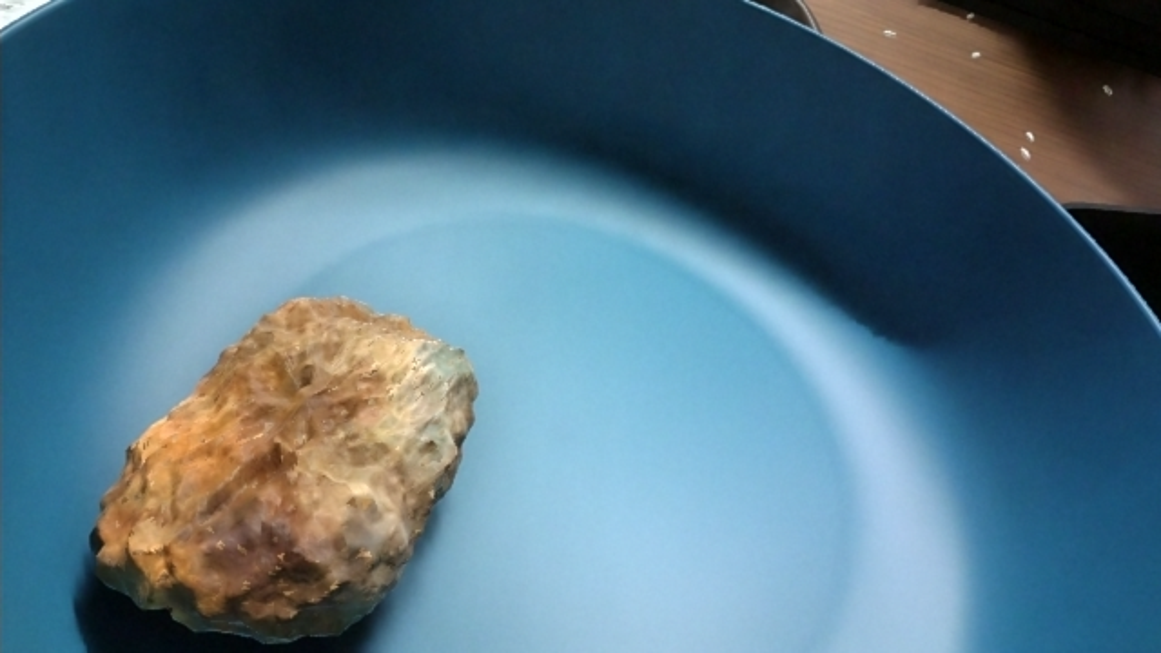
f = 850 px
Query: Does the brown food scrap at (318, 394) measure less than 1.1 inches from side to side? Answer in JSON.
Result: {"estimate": false}
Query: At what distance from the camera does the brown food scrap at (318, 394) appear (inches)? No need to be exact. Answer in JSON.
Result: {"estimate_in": 5}
